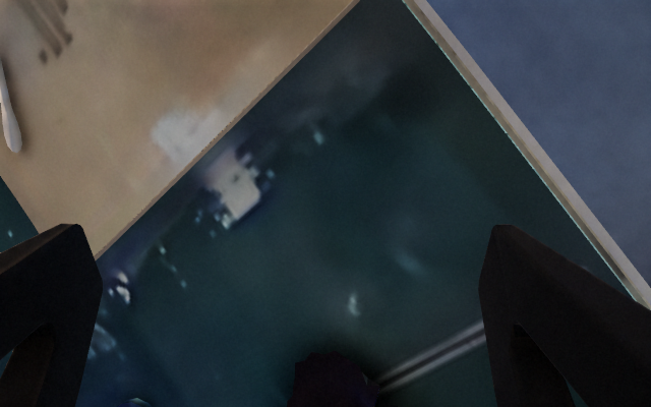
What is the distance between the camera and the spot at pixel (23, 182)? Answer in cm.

20.0 cm.

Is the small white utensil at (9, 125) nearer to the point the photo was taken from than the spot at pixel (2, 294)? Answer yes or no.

No.

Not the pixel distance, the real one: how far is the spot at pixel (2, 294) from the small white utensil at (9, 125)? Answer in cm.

15.9 cm.

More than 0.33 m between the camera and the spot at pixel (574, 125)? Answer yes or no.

Yes.

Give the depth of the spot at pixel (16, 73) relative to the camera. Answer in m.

0.190 m.

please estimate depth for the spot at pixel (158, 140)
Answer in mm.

171 mm.

